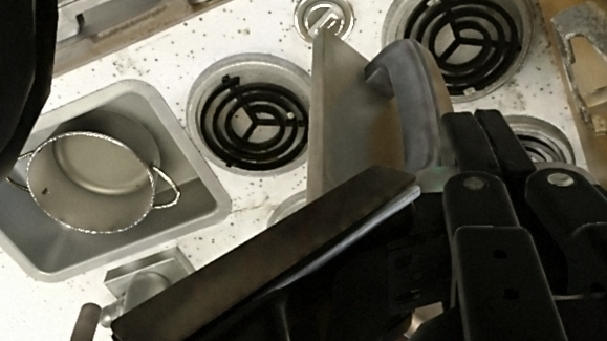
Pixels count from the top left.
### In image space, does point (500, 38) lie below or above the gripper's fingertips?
Point (500, 38) appears above the gripper's fingertips in the image.

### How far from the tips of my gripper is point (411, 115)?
Around 2.7 inches to point (411, 115).

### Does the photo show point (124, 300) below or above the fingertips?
In the photo, point (124, 300) is below the fingertips.

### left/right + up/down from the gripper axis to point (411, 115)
To center point (411, 115) on the tool axis, the gripper moves 0.3 inches to the left and 0.8 inches down.

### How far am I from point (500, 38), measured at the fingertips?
My estimate: 16.7 inches.

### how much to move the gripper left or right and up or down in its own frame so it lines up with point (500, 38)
Shift 4.3 inches to the right and 3.4 inches down.

